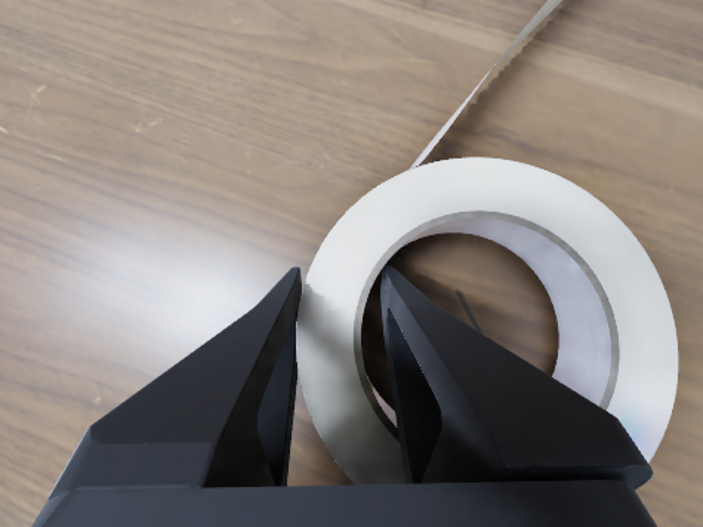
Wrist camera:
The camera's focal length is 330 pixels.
How far from the camera would you say the surface at [511, 125] is? Answer in a sentence.
The surface at [511, 125] lies at roughly 0.142 m from the camera.

If I'm looking through this camera, how far away is the white masking tape at [620, 283]? Answer in a sentence.
The estimated depth of the white masking tape at [620, 283] from the camera is 0.108 m.

What distance is the surface at [188, 215] from the camera at? Answer in a sentence.
In camera coordinates, the surface at [188, 215] has a depth of 0.140 m.

depth check: the surface at [216, 77] beyond the surface at [394, 302]? Yes or no?
Yes.

